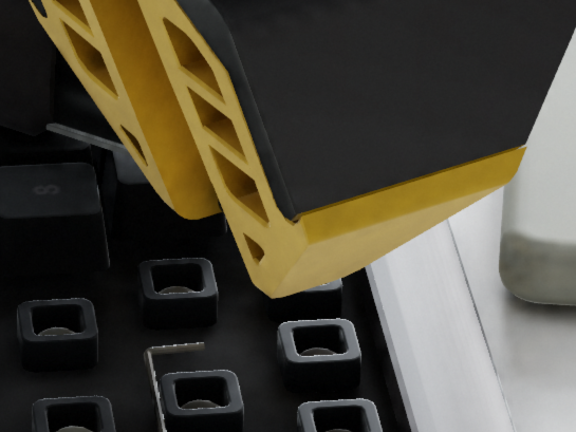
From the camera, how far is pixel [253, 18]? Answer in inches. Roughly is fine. 20 inches
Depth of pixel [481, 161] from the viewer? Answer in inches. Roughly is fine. 21 inches
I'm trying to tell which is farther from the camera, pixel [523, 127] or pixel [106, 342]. pixel [106, 342]
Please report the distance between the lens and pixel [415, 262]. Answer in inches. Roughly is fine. 25 inches
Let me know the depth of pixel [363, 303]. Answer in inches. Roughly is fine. 25 inches
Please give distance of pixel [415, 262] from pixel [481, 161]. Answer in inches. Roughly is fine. 4 inches
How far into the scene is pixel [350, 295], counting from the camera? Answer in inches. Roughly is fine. 25 inches
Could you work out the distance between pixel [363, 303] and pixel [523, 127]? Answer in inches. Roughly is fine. 4 inches
